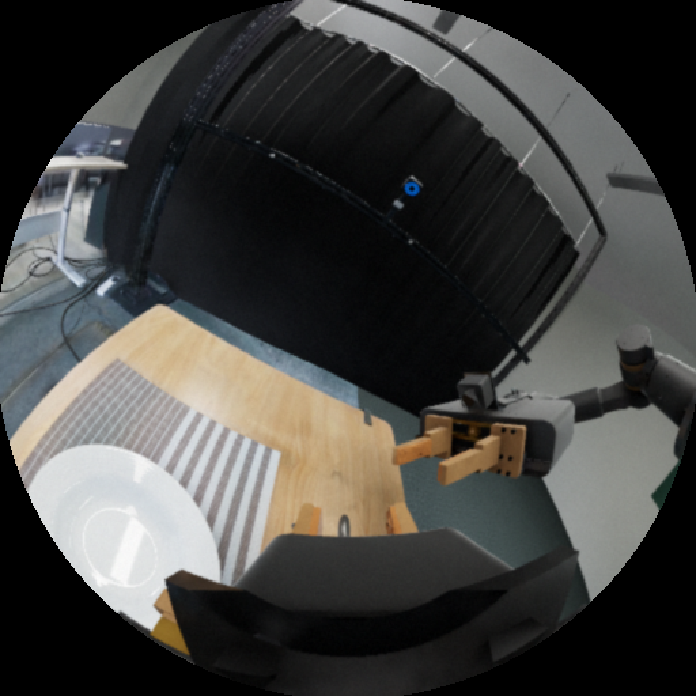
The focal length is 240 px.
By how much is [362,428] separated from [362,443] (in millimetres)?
41

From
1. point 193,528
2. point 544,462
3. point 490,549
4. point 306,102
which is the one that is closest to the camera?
point 544,462

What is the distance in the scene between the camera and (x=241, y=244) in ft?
4.070

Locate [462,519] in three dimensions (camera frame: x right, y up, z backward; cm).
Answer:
(77.8, -116.4, -122.3)

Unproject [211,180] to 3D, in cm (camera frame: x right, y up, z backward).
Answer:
(-81.6, 100.3, -104.2)

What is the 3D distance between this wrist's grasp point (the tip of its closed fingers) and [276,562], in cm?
8.3

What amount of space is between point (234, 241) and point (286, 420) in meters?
1.251

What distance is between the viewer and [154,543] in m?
0.128

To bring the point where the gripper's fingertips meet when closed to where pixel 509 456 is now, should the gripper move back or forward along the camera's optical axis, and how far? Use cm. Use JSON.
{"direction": "forward", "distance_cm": 5.2}

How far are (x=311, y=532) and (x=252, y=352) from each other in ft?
4.771

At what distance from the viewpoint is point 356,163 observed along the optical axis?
3.508ft

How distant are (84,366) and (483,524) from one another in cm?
217.2

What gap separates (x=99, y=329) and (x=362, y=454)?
133.9 centimetres

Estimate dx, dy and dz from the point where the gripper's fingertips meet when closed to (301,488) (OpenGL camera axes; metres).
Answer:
(-0.070, -0.135, -0.224)

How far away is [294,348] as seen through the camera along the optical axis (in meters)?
1.610

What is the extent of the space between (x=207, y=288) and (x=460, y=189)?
169.2 centimetres

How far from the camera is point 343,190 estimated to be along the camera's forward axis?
0.801 m

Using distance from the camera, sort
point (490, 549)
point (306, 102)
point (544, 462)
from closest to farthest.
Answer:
1. point (544, 462)
2. point (306, 102)
3. point (490, 549)

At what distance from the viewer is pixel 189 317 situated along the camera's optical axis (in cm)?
126.6

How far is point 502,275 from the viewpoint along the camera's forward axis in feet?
4.672

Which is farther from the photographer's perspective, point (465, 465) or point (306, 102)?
point (306, 102)

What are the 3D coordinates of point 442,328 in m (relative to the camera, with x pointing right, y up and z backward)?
(0.665, 0.139, -1.616)

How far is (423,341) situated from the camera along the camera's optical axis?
5.488 ft

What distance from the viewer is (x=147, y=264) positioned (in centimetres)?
102.0

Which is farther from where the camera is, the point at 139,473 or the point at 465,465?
the point at 139,473

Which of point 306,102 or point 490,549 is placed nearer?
point 306,102

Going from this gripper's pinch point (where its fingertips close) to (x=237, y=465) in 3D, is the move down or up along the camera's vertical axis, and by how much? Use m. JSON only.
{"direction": "down", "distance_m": 0.088}
